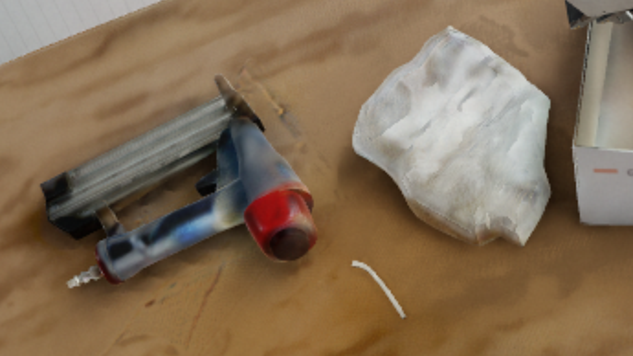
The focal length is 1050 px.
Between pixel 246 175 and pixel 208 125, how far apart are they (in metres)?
0.094

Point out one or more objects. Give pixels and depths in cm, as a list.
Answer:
- crumpled white bag [479, 142]: 90.7 cm

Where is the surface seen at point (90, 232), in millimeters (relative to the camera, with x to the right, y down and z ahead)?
(-209, 50, 1001)

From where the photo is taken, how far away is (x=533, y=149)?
34.94 inches

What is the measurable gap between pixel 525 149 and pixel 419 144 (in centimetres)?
9.2

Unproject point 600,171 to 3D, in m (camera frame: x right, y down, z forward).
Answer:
(0.216, -0.005, 0.786)

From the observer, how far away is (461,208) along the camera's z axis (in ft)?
2.841

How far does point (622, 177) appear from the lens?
0.784 meters

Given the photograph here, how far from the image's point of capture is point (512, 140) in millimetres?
890

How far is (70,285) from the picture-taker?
0.953 meters

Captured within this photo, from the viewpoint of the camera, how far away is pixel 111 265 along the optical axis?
0.931 m

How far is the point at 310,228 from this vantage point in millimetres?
892

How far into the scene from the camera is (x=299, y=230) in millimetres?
886
